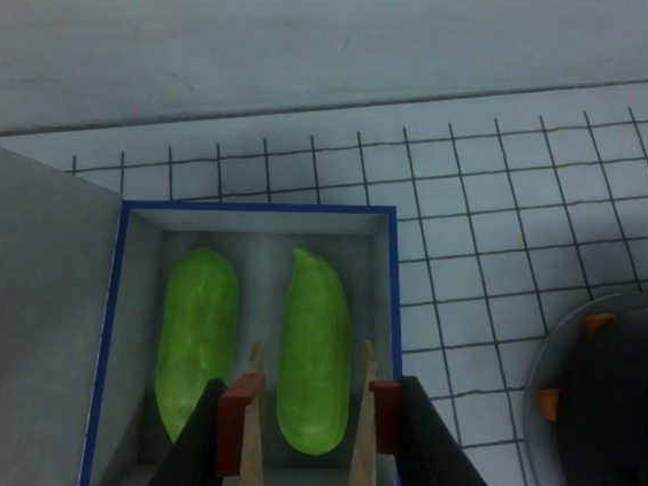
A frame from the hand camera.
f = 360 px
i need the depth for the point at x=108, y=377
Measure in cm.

20.7 centimetres

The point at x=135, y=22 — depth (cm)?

25.8 centimetres

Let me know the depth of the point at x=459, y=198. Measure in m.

0.356 metres

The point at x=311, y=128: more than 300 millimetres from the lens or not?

yep

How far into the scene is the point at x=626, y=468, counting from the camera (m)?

0.233 metres

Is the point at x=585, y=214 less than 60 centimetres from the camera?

yep

